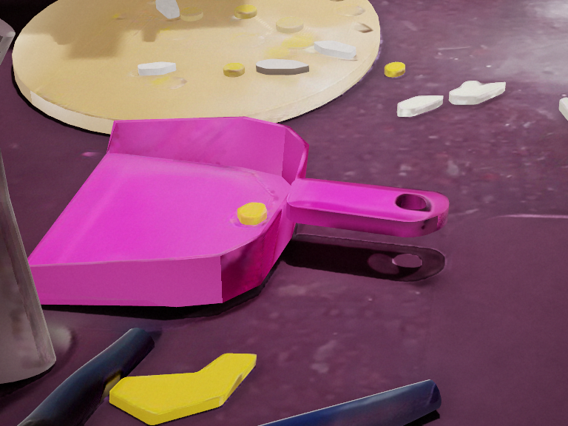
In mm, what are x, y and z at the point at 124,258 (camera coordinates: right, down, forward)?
(-73, 21, 793)

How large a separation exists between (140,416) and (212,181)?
185 mm

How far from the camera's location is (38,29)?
0.996 metres

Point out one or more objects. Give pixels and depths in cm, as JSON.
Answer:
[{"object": "yellow angular fragment", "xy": [166, 394], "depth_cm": 70.0}, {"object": "pink dustpan", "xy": [188, 181], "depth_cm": 85.0}, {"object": "navy handled nippers", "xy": [126, 352], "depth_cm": 72.2}]

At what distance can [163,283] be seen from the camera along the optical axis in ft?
2.472

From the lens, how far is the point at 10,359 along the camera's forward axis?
713 millimetres

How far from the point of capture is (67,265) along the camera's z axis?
2.481 feet

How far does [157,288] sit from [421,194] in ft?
0.412

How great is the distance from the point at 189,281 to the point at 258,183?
0.350ft

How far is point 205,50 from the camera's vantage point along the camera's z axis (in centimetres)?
96.0

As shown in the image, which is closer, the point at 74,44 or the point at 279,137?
the point at 279,137

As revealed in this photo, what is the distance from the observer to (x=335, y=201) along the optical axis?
0.776 m

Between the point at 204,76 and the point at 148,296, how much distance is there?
0.204 m

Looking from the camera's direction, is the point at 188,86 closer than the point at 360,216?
No

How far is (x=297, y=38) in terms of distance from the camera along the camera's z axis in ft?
3.168

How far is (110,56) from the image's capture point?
961 mm

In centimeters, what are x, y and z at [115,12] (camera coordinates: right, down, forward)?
(-9.8, -11.7, 101.1)
